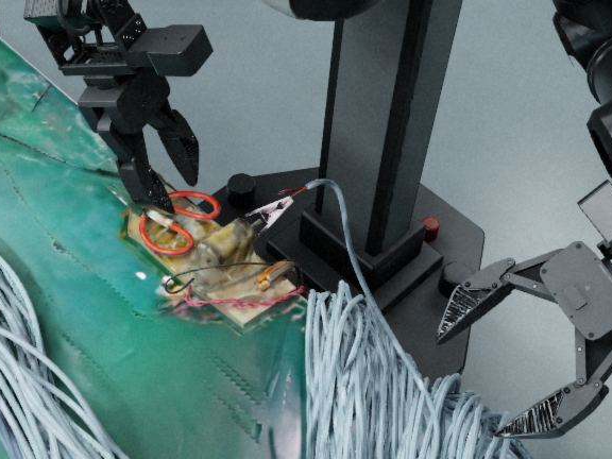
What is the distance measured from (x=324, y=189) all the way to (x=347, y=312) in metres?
0.608

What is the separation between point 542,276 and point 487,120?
1.678m

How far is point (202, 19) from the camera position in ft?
8.425

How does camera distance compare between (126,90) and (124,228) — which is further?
(124,228)

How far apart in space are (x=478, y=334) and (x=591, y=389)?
126.7 cm

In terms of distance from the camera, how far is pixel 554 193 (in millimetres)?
2256

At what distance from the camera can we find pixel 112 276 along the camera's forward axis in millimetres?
1081

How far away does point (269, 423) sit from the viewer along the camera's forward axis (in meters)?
0.978

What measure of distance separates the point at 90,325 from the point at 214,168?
4.016 feet

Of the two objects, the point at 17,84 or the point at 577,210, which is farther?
the point at 577,210

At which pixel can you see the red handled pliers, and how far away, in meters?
(162,220), 1.110 meters

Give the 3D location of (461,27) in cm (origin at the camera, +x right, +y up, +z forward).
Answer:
(43.6, 56.8, 262.3)

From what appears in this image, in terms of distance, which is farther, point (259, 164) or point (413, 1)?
point (259, 164)

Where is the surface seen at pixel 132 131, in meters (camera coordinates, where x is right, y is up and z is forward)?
(-0.178, 0.101, 0.973)

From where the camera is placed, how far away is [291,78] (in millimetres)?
2448

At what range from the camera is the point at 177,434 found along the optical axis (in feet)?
3.167

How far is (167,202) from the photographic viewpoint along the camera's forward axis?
1052 millimetres

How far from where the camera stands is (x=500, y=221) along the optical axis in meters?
2.191
